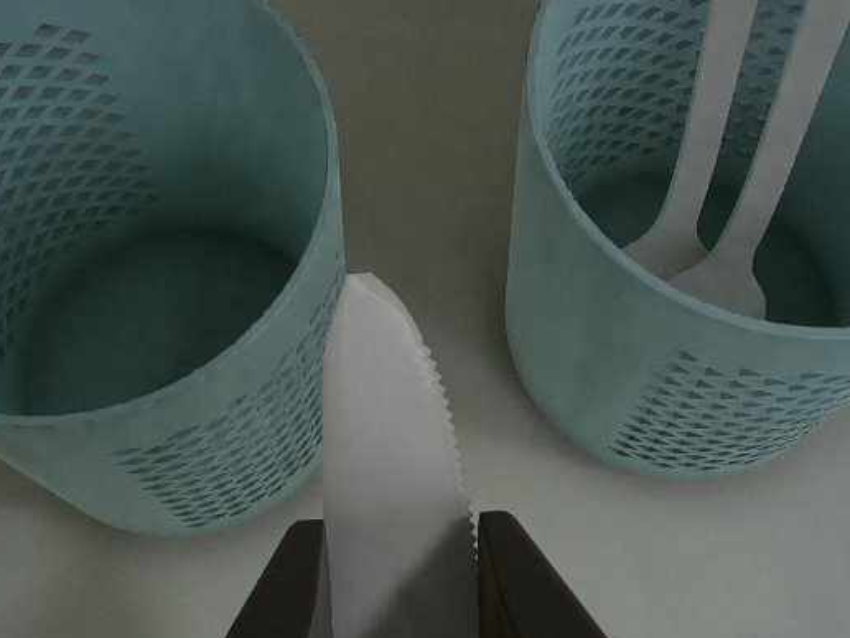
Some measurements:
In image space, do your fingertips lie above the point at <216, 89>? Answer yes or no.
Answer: No.
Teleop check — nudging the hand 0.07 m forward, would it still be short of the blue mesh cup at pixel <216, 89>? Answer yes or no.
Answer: Yes.
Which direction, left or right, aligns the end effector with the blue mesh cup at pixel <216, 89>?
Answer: Left.
